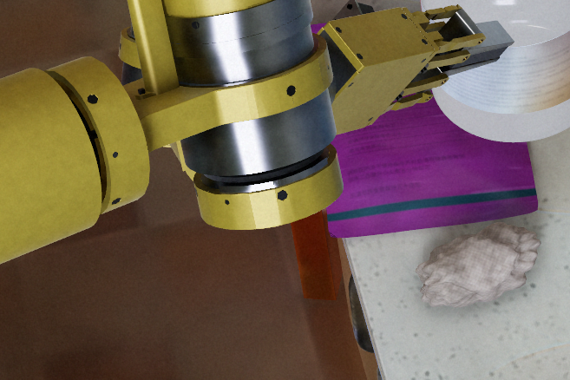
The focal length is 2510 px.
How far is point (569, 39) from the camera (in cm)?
188.6
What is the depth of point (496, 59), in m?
1.854
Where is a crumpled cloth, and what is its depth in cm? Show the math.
Location: (465, 281)
Endpoints: (420, 289), (540, 244)
Apparent span = √((540 - 420)² + (289 - 244)²) = 128 px
Real span ≈ 9.7 cm
Distance = focal length × real span / apparent span = 2510 × 9.7 / 128 = 190.2 cm
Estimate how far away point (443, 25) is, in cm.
178.5
